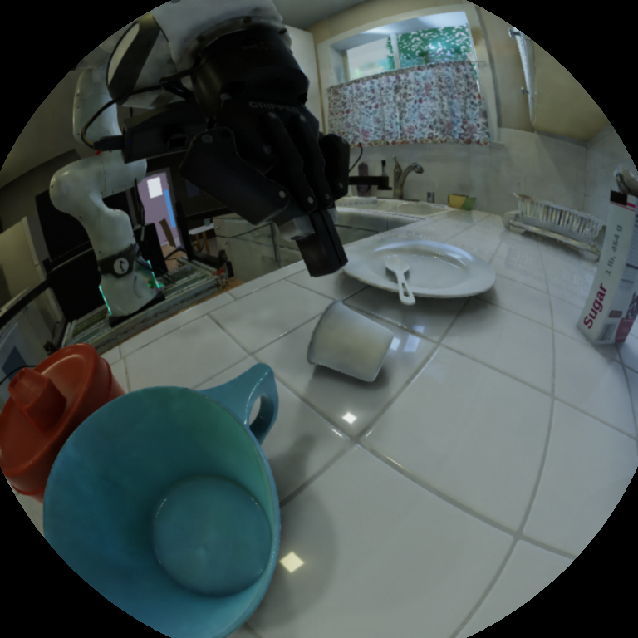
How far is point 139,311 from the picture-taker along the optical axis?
472 mm

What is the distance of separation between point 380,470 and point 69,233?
983 millimetres

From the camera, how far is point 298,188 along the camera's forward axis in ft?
0.39

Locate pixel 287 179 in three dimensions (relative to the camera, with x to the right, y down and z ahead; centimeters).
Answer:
(-1.7, -7.6, 11.6)

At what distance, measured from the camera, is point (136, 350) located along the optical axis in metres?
0.21

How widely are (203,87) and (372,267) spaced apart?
27.4cm

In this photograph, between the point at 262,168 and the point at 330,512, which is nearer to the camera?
the point at 330,512

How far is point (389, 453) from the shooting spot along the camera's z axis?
0.11 m

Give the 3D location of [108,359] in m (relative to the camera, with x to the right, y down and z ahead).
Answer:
(-0.233, 0.045, 0.195)

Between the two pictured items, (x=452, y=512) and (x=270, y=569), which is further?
(x=452, y=512)

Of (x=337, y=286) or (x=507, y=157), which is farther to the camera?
(x=507, y=157)

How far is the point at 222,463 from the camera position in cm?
9.3

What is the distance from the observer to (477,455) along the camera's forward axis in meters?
0.10

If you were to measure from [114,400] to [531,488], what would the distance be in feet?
0.70

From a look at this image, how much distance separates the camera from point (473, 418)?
0.399 feet

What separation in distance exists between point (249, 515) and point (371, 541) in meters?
0.06

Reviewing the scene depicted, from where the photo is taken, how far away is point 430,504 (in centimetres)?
8.5
